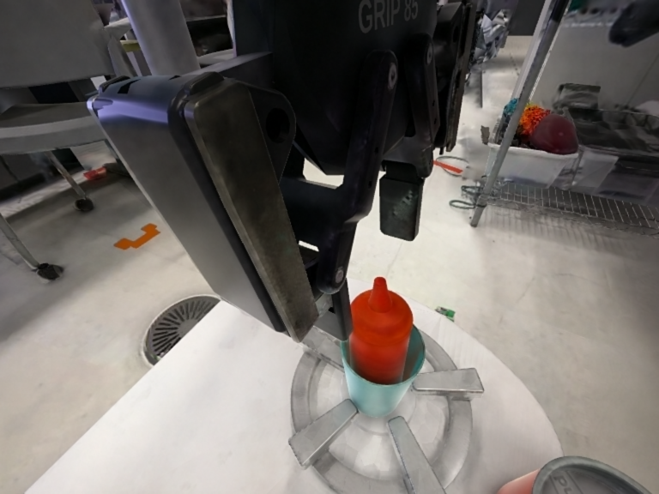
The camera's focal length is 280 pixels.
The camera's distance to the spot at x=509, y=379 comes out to 22.1 centimeters.
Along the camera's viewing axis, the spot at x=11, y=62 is 64.1 centimeters out.
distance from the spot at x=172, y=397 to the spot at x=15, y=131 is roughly 92.6 centimeters
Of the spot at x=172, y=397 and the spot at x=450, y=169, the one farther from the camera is the spot at x=450, y=169.
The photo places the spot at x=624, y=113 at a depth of 110.4 centimeters.
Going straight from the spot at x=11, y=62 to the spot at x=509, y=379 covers 110.1 centimeters.
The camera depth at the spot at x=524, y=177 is 97.7 centimeters.
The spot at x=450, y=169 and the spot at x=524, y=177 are 43.7 centimeters apart.
